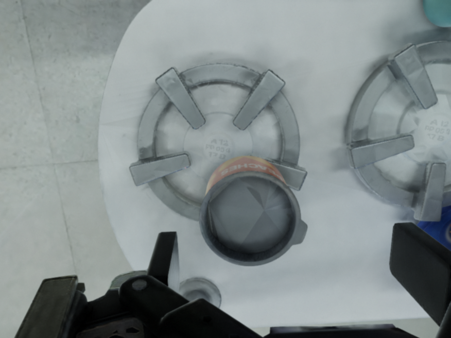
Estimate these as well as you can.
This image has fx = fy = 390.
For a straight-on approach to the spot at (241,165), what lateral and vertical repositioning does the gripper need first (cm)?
left by 0.7cm, then up by 0.4cm
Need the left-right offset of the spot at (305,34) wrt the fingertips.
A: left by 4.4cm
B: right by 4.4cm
B: right by 4.4cm
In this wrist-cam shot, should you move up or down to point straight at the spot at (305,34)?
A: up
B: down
A: up
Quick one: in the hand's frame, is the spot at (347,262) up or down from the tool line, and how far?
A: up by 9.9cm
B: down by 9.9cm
B: down by 9.9cm
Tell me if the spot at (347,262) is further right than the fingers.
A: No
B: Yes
B: Yes
